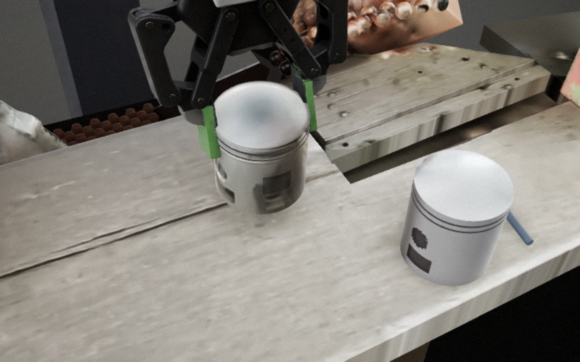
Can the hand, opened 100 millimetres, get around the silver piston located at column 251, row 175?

yes

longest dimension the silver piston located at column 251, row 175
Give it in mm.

approx. 95 millimetres

